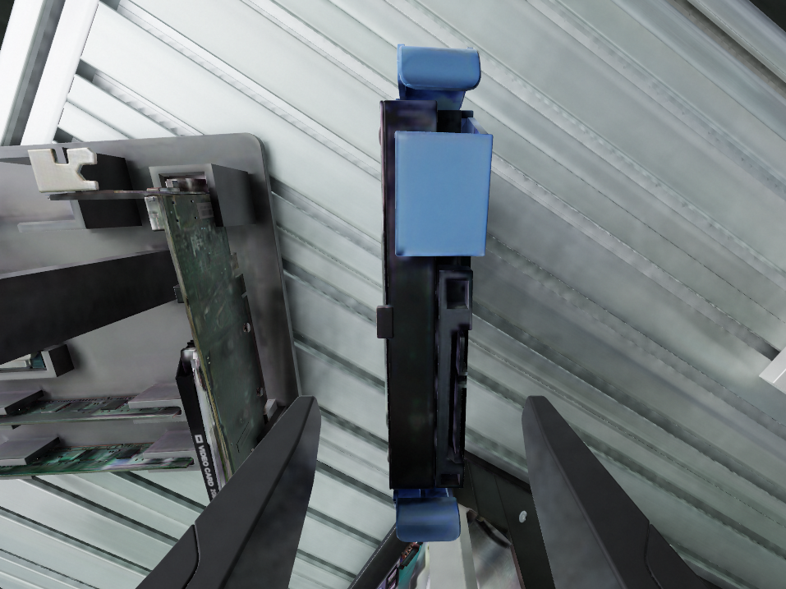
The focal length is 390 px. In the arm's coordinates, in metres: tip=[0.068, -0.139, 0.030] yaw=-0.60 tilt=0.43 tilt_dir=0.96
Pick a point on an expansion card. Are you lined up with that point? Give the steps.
Expansion card: at (196, 244)
Where the gripper would land: (421, 397)
Gap right in the picture ~ -0.099 m
Gap up in the picture ~ 0.033 m
Picture right, in the arm's axes = (cos(yaw), sin(yaw)) = (cos(-0.60), sin(-0.60)) = (0.825, -0.565)
Picture up, in the arm's axes = (-sin(yaw), cos(yaw)) = (0.565, 0.825)
Move = gap right * picture right + gap up * picture up = -0.099 * (0.825, -0.565) + 0.033 * (0.565, 0.825) = (-0.063, 0.083) m
Target = tip + move = (0.068, -0.139) + (-0.063, 0.083) = (0.005, -0.056) m
Distance to move = sqrt((-0.063)**2 + 0.083**2) = 0.104 m
Lined up (within 0.02 m)? 0.104 >= 0.02, so no
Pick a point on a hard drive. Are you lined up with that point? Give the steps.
Hard drive: at (425, 214)
Where the gripper would land: (421, 397)
Gap right in the picture ~ 0.001 m
Gap up in the picture ~ 0.048 m
Picture right, in the arm's axes = (cos(yaw), sin(yaw)) = (cos(-0.60), sin(-0.60)) = (0.825, -0.565)
Picture up, in the arm's axes = (-sin(yaw), cos(yaw)) = (0.565, 0.825)
Move = gap right * picture right + gap up * picture up = 0.001 * (0.825, -0.565) + 0.048 * (0.565, 0.825) = (0.028, 0.039) m
Target = tip + move = (0.068, -0.139) + (0.028, 0.039) = (0.096, -0.100) m
Distance to move = sqrt(0.028**2 + 0.039**2) = 0.048 m
Lined up (within 0.02 m)? 0.048 >= 0.02, so no
